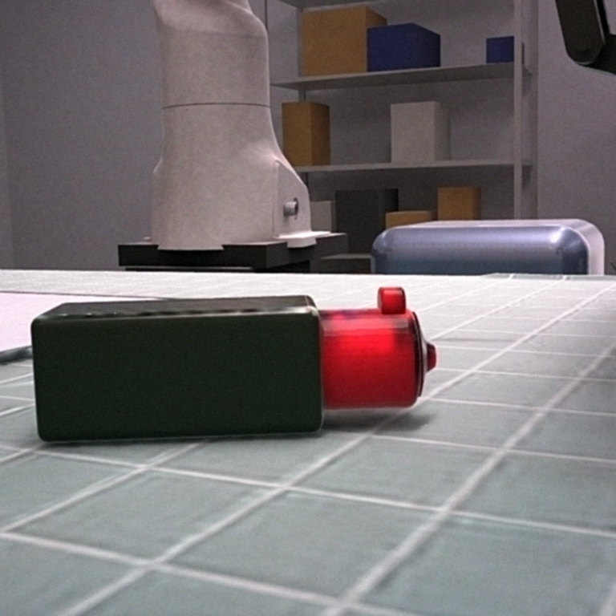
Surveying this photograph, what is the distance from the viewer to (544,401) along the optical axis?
279mm

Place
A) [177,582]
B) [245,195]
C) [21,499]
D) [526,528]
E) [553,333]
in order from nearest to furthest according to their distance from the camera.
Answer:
1. [177,582]
2. [526,528]
3. [21,499]
4. [553,333]
5. [245,195]

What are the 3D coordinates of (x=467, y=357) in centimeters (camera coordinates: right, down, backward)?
(6.3, 2.0, -35.6)

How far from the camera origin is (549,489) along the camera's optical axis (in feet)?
0.647

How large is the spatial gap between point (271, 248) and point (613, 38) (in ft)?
1.894

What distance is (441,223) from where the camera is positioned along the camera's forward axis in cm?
99.5

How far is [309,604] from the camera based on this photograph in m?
0.145

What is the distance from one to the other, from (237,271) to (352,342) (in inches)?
24.15

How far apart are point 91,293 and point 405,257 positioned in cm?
37.1

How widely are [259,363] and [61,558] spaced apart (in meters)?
0.087

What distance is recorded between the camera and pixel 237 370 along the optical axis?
241 millimetres

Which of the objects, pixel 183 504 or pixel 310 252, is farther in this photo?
pixel 310 252

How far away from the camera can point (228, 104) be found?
2.851 feet

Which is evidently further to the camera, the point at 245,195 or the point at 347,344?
the point at 245,195

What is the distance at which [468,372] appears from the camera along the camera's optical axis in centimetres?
32.6

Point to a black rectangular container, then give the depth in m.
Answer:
(156, 390), 0.240 m

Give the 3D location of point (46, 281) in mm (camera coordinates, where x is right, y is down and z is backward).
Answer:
(-215, -21, -742)

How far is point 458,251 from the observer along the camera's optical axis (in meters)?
0.889
